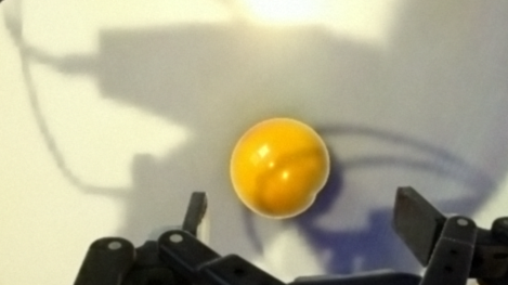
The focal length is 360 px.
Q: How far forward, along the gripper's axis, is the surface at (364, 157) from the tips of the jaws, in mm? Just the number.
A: 78
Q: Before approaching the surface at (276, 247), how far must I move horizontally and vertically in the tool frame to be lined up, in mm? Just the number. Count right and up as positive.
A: [2, -79]
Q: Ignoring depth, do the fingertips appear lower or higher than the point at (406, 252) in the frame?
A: higher
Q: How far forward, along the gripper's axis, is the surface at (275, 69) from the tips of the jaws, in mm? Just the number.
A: 78
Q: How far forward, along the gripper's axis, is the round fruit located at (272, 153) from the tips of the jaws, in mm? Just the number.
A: 30
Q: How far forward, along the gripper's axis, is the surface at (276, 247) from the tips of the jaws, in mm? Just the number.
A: 79
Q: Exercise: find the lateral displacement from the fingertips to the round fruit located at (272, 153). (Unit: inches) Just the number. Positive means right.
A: -0.4
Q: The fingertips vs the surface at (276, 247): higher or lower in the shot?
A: higher
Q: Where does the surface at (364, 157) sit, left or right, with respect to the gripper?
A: right
